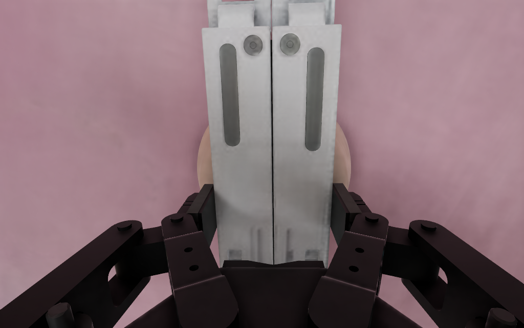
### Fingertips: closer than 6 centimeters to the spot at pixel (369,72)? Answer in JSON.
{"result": false}

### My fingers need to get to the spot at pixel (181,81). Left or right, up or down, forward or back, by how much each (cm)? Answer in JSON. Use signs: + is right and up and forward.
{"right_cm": -6.5, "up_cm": 6.1, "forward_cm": 6.5}

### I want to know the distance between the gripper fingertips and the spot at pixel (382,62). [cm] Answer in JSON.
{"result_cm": 12.2}

